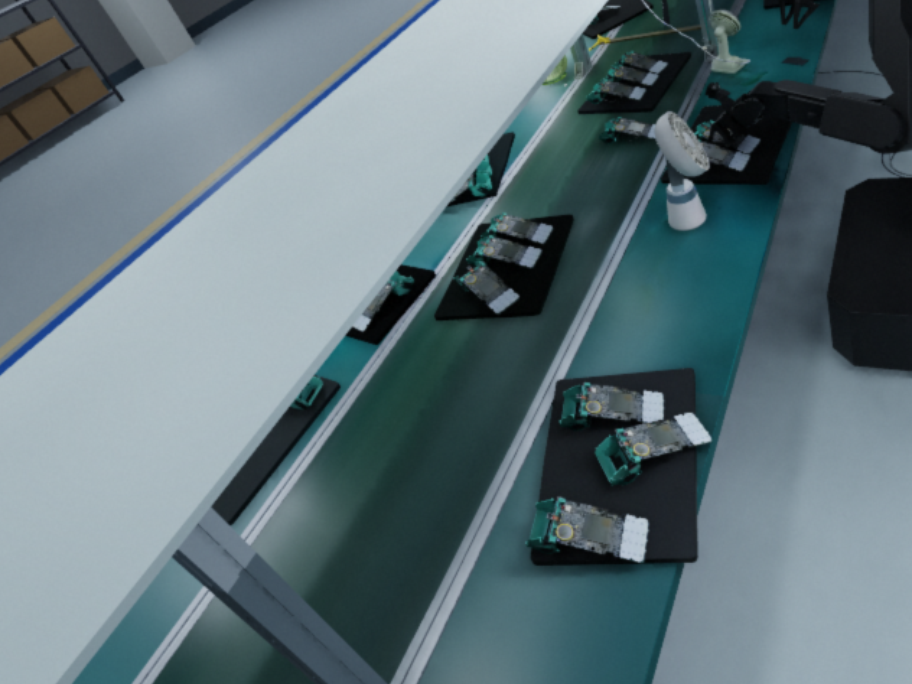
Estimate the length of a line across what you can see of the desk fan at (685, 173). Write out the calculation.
Physical span ≈ 25.2 cm
Edge pixels: (676, 114), (694, 227)
Span in the image = √((694 - 676)² + (227 - 114)²) = 114 px
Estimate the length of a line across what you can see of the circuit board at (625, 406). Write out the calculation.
Physical span ≈ 17.5 cm
Edge pixels: (562, 406), (663, 406)
Span in the image = 663 - 562 = 101 px
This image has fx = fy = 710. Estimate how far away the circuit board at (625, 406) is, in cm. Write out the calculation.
Distance = focal length · physical span / span in the image = 710 · 17.5 / 101 = 123.0 cm
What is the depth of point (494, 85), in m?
1.186
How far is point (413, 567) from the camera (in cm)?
112.0
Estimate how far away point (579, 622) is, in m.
0.968
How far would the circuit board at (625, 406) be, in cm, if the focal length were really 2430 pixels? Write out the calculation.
Distance = focal length · physical span / span in the image = 2430 · 17.5 / 101 = 421.0 cm
